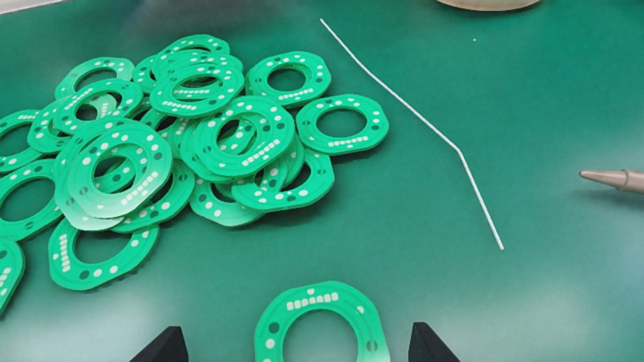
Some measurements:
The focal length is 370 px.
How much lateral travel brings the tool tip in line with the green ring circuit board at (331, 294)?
right: 10 millimetres
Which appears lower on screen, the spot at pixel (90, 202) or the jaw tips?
the jaw tips
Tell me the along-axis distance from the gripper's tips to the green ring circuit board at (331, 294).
24 millimetres
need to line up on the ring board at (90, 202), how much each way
left: 83 millimetres, then up: 8 millimetres
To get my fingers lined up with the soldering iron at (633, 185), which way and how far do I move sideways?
right: 114 millimetres
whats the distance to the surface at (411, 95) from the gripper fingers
128 millimetres
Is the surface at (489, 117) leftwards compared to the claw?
no
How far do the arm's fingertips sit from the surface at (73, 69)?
205 millimetres
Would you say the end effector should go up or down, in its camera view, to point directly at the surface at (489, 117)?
up
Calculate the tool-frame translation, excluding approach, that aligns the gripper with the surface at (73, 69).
left: 135 millimetres, then up: 39 millimetres
